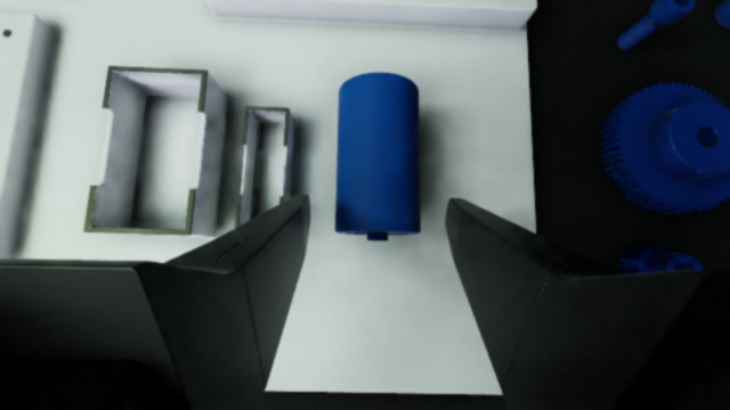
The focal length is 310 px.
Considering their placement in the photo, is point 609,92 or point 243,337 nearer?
point 243,337

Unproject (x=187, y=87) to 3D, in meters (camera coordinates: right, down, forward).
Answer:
(-0.076, -0.051, 0.134)

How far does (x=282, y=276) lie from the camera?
0.262 ft

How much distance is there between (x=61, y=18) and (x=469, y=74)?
0.638 ft

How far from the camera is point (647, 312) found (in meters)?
0.041

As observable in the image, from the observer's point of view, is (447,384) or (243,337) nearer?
(243,337)

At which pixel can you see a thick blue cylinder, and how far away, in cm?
(368,125), 11.0 cm

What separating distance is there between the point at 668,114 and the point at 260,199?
0.185 meters

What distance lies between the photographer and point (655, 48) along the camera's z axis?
6.35 inches

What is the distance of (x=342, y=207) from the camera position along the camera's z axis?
0.369ft

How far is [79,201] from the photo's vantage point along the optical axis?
136mm

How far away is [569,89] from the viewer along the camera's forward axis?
0.157 m

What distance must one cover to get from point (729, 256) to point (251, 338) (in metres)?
0.213

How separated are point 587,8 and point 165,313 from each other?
0.221m

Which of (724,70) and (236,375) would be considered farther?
(724,70)

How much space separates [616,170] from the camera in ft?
0.486

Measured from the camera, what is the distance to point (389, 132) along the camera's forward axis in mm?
110

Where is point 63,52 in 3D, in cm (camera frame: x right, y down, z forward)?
(-14.0, -7.1, 14.5)
